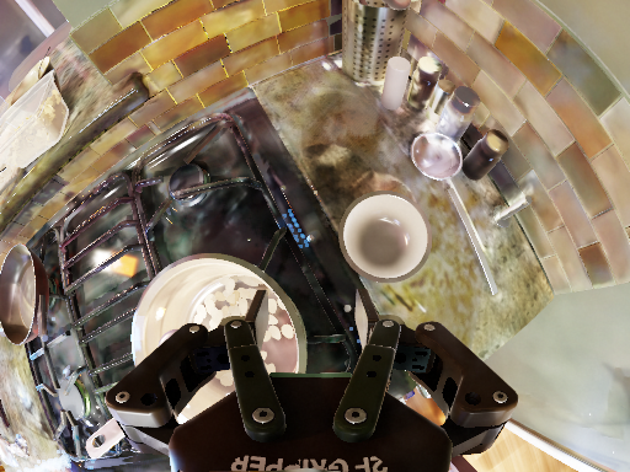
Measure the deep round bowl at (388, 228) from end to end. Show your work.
Physical span ≈ 12.0 cm
Opposite edges: (385, 190), (385, 282)
Span in the image = 282 − 190 = 92 px
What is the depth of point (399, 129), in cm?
46.0
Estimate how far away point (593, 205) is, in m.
0.237
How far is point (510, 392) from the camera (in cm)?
6.8
